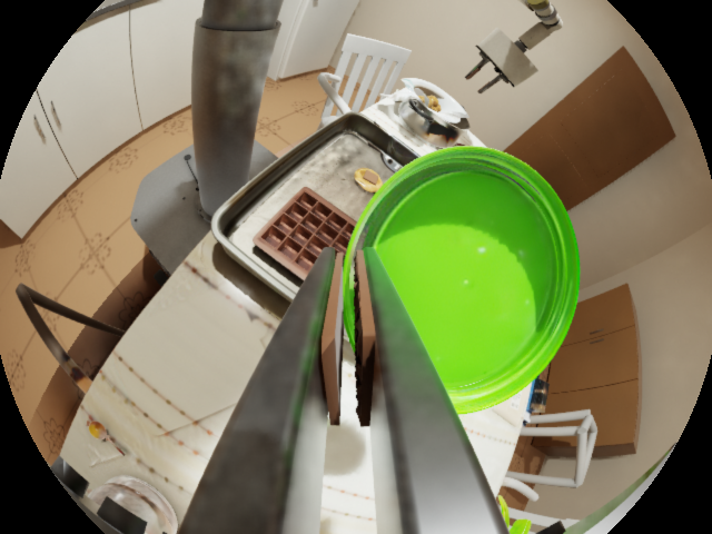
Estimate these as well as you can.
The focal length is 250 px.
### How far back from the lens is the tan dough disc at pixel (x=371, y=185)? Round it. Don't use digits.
eighteen inches

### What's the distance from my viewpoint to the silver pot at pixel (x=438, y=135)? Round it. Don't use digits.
twenty-four inches

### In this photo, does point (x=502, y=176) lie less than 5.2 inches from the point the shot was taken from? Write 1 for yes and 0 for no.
1

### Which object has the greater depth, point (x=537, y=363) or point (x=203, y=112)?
point (x=203, y=112)

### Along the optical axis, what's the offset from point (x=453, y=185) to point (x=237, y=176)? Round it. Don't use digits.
nineteen inches

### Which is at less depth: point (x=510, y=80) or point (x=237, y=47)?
point (x=237, y=47)

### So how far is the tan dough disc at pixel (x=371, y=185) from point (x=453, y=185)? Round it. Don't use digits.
fifteen inches

